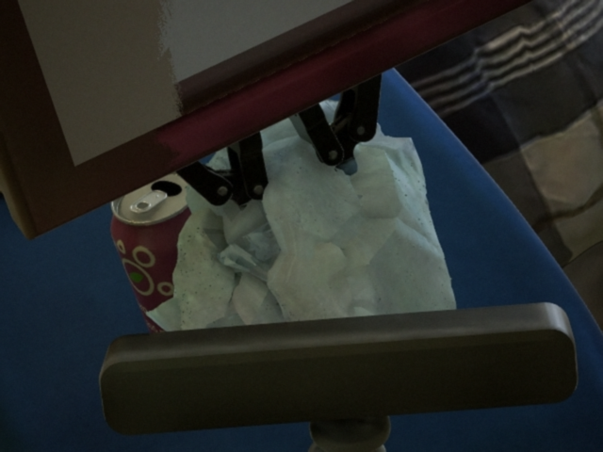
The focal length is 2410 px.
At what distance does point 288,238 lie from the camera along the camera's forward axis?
1.191m

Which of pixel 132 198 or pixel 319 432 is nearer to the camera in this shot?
pixel 319 432

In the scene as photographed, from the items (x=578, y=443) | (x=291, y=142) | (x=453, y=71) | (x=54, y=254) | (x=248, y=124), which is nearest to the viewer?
(x=248, y=124)

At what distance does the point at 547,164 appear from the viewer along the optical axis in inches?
85.71

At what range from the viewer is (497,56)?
7.061 ft

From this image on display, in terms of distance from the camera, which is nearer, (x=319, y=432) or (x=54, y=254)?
(x=319, y=432)

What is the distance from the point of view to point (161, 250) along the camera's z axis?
4.474 feet

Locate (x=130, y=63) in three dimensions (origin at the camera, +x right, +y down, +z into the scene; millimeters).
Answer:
(-46, -44, 654)

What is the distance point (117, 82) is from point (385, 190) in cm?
57.5

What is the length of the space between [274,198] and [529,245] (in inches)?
11.58

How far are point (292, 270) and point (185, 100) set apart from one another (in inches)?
20.42

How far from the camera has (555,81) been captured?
7.090ft

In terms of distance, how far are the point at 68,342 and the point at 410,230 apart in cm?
33.6

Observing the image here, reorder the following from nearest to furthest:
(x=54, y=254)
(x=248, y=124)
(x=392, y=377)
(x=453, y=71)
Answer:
(x=248, y=124) < (x=392, y=377) < (x=54, y=254) < (x=453, y=71)

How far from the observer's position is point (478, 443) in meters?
1.324

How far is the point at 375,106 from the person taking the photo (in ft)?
3.976

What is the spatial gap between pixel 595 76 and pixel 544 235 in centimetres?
15.4

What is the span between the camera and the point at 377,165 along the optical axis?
1227mm

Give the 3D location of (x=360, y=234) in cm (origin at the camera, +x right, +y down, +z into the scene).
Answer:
(2.9, 0.4, 120.5)

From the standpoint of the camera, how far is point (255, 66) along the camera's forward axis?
675 mm

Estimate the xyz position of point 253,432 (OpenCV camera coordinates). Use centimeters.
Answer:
(-2.7, 11.8, 137.7)

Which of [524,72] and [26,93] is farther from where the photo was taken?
[524,72]

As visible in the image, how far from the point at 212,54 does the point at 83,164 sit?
0.049m
